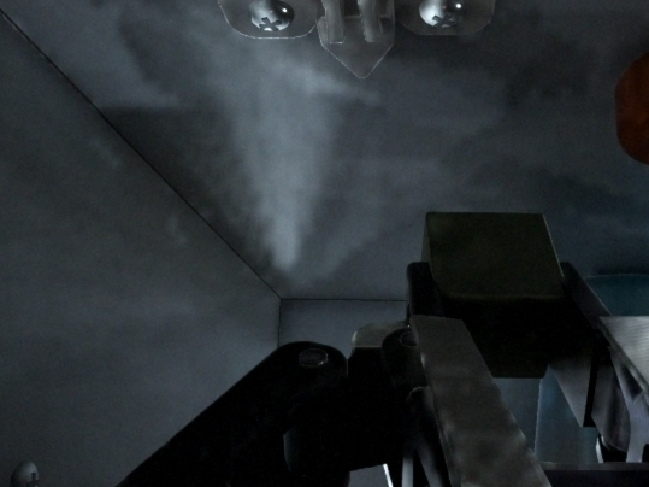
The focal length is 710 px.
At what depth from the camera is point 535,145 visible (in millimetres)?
165

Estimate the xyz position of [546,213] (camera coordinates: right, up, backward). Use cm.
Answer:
(6.8, 0.9, -21.4)

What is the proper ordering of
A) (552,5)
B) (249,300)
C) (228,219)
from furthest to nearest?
(249,300) > (228,219) > (552,5)

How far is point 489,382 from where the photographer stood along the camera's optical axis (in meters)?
0.100

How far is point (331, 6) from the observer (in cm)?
10.1

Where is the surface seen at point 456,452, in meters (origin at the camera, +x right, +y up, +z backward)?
(0.015, -0.023, -0.079)

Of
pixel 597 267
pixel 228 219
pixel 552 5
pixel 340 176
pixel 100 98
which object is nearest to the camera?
pixel 552 5

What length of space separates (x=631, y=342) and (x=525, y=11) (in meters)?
0.057

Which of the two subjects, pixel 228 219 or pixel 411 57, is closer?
pixel 411 57

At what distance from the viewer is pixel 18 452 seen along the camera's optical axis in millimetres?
129

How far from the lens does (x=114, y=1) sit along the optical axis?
0.383 feet

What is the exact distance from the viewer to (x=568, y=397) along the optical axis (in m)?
0.149

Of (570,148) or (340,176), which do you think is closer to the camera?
(570,148)

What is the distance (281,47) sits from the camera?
12.8 centimetres

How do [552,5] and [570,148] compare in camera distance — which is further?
[570,148]

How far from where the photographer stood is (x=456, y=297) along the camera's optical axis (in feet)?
0.503

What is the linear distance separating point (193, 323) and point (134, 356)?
4.7cm

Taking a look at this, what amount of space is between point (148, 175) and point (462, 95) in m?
0.088

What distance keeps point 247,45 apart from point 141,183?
0.222 ft

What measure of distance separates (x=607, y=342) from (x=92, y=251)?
108mm

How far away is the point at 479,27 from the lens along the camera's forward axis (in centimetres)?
11.5

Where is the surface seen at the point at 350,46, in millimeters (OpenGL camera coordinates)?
(4, 32, -115)

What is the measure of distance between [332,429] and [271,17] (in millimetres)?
69
